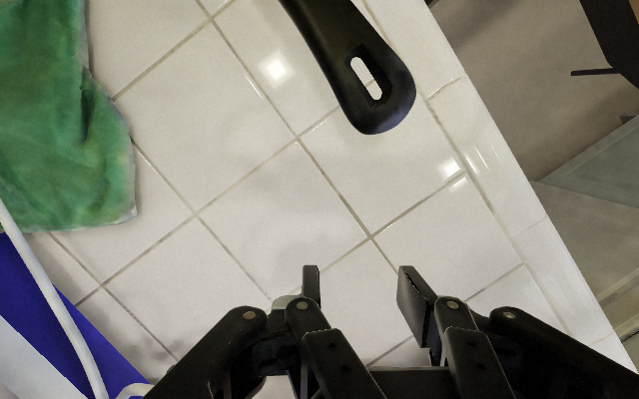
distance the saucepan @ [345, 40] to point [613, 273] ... 85.1cm.
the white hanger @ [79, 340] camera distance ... 23.4cm.
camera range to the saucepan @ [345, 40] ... 15.7cm.
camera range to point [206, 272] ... 30.5cm.
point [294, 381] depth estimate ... 11.5cm.
